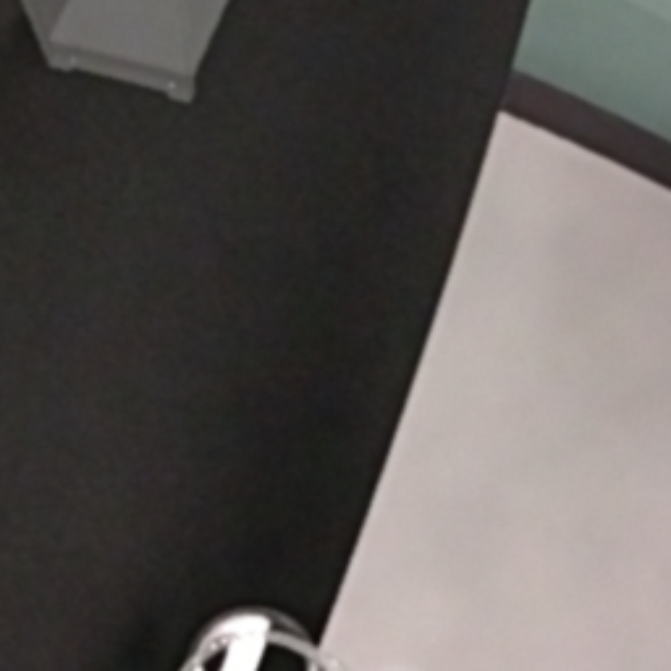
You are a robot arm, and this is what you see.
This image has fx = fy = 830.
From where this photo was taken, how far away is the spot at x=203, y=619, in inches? The camera is separated from the spot at x=203, y=619 by 8.2 inches.
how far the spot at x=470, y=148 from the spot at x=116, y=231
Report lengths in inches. As the crow flies, the spot at x=470, y=148 to the spot at x=116, y=231 is 4.1 inches.
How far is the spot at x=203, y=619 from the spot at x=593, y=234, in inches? The segment joining the spot at x=203, y=619 and the spot at x=593, y=234 has a length of 37.9 inches.
